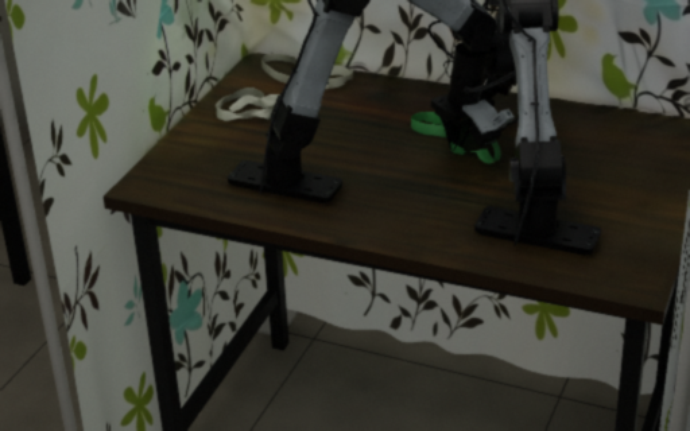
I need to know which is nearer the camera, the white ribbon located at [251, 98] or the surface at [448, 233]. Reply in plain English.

Comparing how far the white ribbon located at [251, 98] and the surface at [448, 233] are from the camera, the nearer is the surface at [448, 233].

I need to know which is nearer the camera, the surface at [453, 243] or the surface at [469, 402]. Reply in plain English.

Comparing how far the surface at [453, 243] and the surface at [469, 402] are from the camera, the nearer is the surface at [453, 243].

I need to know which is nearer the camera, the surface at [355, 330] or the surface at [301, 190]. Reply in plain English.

Comparing how far the surface at [355, 330] and the surface at [301, 190] are from the camera, the nearer is the surface at [301, 190].

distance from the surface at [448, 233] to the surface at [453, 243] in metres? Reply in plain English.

In the real scene, the surface at [448, 233] and the surface at [453, 243] are separated by 0.03 m, point to point.

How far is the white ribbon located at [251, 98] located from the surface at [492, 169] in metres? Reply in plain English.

From the white ribbon located at [251, 98] to the surface at [492, 169] it is 0.52 m.

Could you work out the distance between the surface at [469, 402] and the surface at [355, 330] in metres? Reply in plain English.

A string stretched from the surface at [469, 402] to the surface at [355, 330] would measure 0.37 m.

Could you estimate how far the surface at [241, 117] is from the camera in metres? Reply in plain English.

In camera coordinates, the surface at [241, 117] has a depth of 2.59 m.

